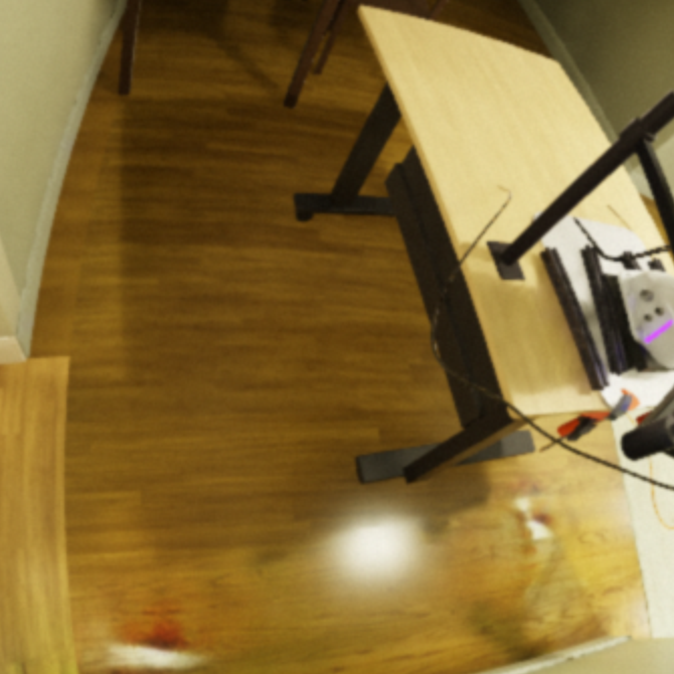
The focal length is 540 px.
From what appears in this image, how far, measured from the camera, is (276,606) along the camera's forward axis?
1369mm

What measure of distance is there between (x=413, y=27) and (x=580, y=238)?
30.79 inches

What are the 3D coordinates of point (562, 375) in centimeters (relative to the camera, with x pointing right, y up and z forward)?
(40.1, -5.6, 91.2)

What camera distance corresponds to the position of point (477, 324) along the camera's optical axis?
124.6cm

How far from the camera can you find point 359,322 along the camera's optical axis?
1.913m

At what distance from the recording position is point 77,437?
1443 mm

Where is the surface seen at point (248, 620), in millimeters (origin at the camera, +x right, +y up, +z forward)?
(-264, -760, 1328)

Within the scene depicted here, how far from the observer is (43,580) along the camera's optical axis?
1222 mm

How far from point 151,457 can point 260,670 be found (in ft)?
2.227

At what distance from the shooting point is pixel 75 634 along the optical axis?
3.858 ft

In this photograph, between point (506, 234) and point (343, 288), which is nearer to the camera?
point (506, 234)

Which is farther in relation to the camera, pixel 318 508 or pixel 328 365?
pixel 328 365

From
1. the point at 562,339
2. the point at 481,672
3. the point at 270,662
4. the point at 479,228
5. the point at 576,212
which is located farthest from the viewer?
the point at 481,672

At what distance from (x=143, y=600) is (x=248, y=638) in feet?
1.022

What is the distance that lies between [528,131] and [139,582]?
5.102ft

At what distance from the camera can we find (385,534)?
156.6 cm

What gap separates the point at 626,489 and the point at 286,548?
1.437 meters

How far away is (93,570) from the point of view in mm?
1277

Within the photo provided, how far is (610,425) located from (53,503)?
211.5cm

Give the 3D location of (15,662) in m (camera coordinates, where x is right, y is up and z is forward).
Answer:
(-0.908, -0.780, 1.086)

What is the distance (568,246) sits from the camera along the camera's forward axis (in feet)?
3.532

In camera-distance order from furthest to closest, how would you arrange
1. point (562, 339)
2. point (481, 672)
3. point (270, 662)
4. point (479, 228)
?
point (481, 672) > point (270, 662) > point (479, 228) > point (562, 339)

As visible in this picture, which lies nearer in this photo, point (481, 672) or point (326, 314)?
point (481, 672)
